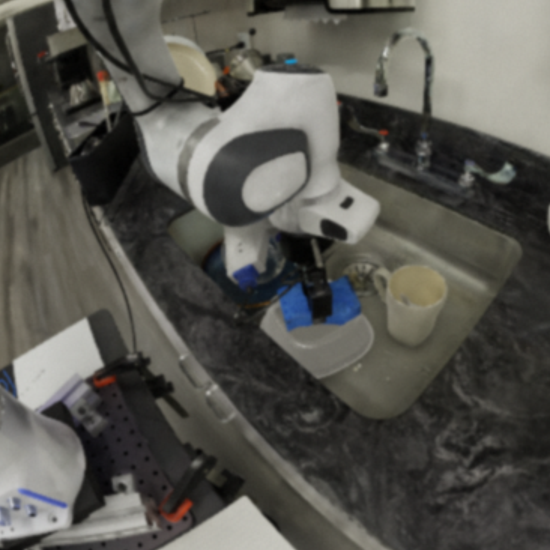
Question: How far does the beige mug near (407, 281) lie from the point of view of this shot in centimeters?
Answer: 55

Question: Depth estimate for point (436, 53), please. Report lengths in centimeters.
Answer: 52

Question: Find the depth of the utensil holder near (114, 157). Report lengths in centimeters.
Answer: 66

Question: What's the distance to point (380, 379) from the camera position in centimeters?
Answer: 52

Question: depth check: point (66, 296) vs point (151, 436), which is farther
Answer: point (66, 296)

Question: Depth check: which is nearer the camera, point (114, 209) or point (493, 403)?
Answer: point (493, 403)

Question: Is the camera more than 21cm away from point (531, 160)? Write 1 for yes and 0 for no.
Answer: 1

